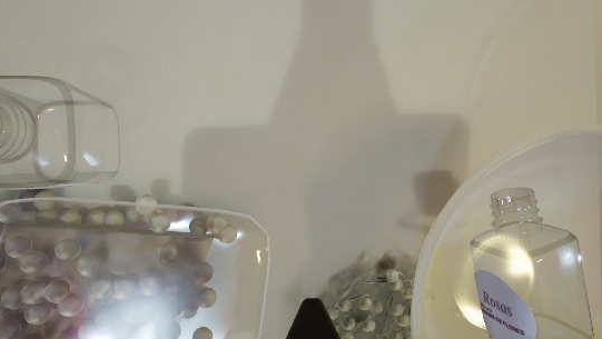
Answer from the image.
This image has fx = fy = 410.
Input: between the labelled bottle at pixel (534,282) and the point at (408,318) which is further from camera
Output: the point at (408,318)
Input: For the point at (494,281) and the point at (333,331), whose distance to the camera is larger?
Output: the point at (494,281)
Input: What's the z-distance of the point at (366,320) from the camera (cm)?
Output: around 15.5 cm
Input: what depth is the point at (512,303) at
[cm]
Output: around 13.7 cm
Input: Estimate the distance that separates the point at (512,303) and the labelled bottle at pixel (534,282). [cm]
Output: around 1.1 cm
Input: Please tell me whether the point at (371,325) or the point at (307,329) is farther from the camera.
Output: the point at (371,325)
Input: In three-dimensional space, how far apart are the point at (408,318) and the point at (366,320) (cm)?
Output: around 1.7 cm
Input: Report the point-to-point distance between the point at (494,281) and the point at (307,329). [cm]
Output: around 8.8 cm
